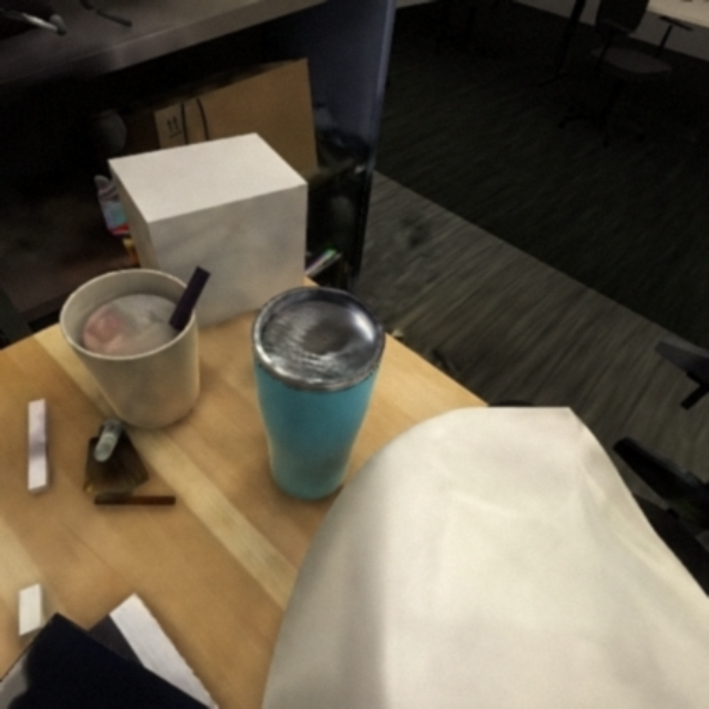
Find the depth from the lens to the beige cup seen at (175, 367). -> I'd say 384 millimeters.
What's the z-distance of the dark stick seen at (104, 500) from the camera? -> About 388 millimeters.
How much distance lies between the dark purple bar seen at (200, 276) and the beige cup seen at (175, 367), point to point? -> The distance is about 77 millimeters.
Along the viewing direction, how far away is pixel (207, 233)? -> I'd estimate 441 millimeters.
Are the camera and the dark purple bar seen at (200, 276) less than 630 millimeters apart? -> yep
